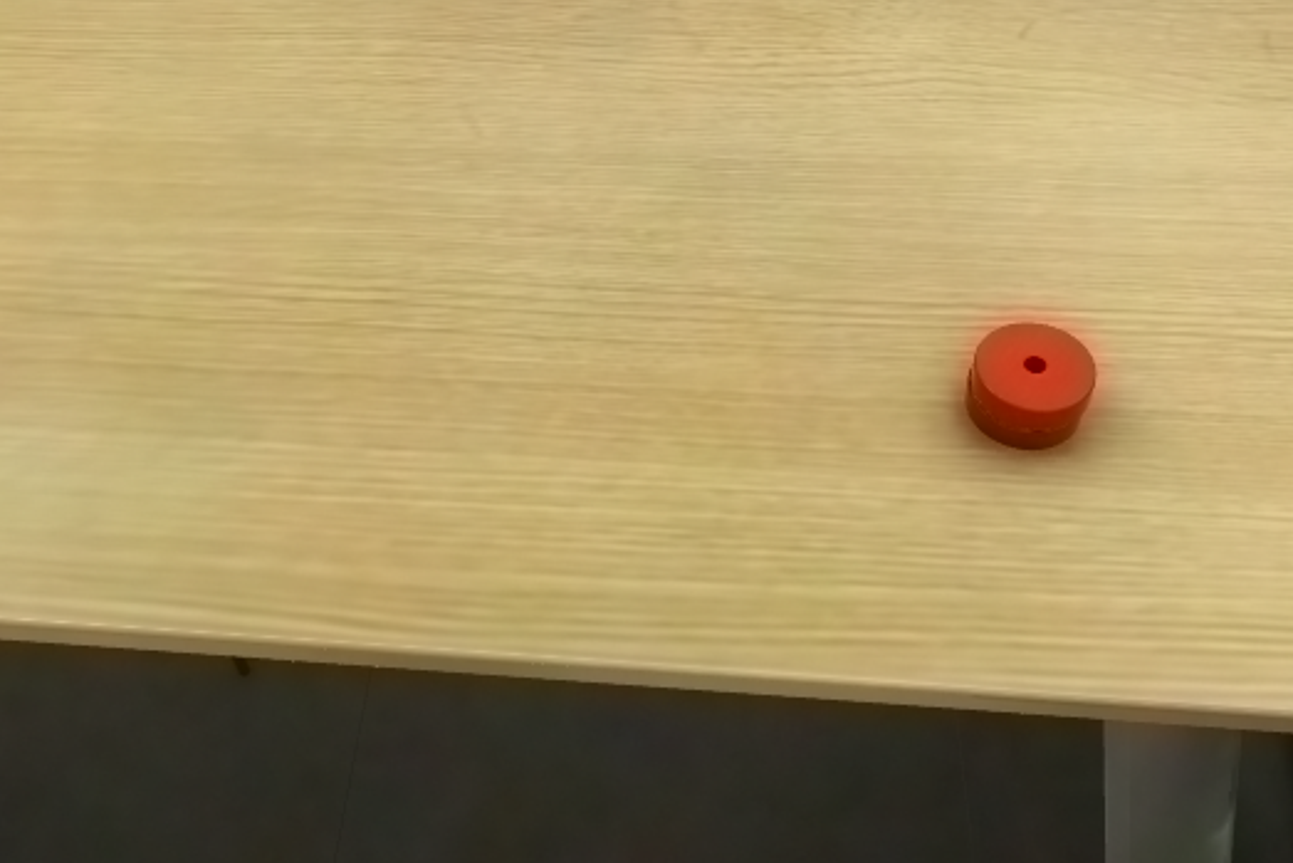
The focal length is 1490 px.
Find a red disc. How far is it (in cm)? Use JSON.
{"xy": [1017, 382], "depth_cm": 45.0}
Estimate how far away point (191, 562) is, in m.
0.44
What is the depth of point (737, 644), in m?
0.41
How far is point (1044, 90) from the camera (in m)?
0.58
